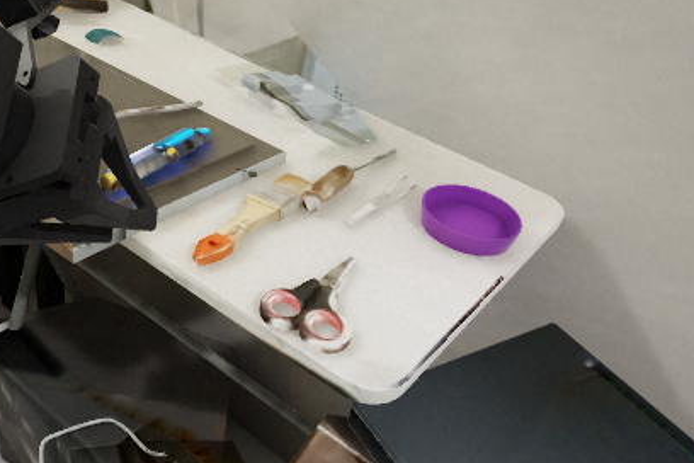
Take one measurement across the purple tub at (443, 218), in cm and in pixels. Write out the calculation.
Physical span ≈ 9.7 cm
Opposite edges: (422, 204), (517, 236)
Span in pixels = √((517 − 422)² + (236 − 204)²) = 100 px
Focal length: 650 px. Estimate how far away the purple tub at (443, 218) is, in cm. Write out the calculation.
Depth = focal length × physical span / span in pixels = 650 × 9.7 / 100 = 63.0 cm
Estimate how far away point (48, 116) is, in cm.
29.0
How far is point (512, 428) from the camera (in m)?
0.515
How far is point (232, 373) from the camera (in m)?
0.846
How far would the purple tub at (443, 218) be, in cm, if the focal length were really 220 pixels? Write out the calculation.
Depth = focal length × physical span / span in pixels = 220 × 9.7 / 100 = 21.3 cm
